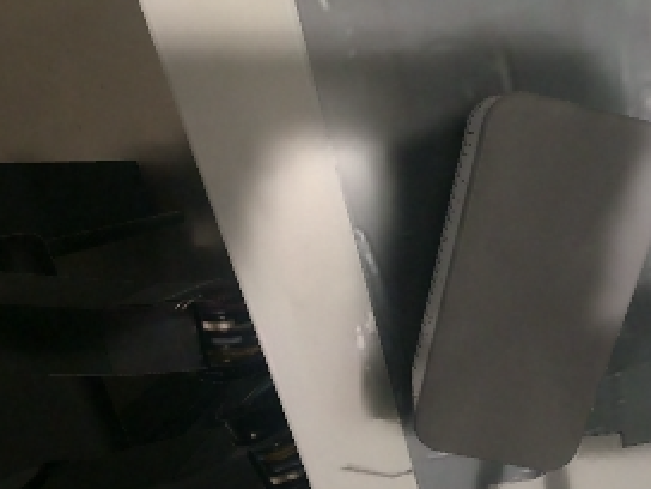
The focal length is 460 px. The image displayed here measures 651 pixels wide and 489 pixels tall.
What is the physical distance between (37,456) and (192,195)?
0.543 m

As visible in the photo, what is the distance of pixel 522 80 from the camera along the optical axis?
213 millimetres

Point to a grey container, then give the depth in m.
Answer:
[563,180], 0.165 m

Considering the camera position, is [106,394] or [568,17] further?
[106,394]

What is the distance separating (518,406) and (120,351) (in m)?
0.486

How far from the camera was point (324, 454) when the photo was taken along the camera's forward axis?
0.281m

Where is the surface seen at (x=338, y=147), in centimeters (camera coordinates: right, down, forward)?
(1.0, -4.8, 24.2)

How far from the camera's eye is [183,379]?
1.177 meters

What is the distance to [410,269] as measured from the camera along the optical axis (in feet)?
0.803

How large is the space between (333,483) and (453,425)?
12.2 cm

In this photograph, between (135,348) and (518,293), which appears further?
(135,348)

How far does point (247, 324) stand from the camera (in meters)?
0.547

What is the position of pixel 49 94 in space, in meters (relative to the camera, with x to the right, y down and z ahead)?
(-0.523, -0.290, 1.117)

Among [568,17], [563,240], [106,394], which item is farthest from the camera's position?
[106,394]

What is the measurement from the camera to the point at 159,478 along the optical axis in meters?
0.610

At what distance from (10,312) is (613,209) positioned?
60.5cm

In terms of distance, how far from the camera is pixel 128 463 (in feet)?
2.229

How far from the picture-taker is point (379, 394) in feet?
0.866
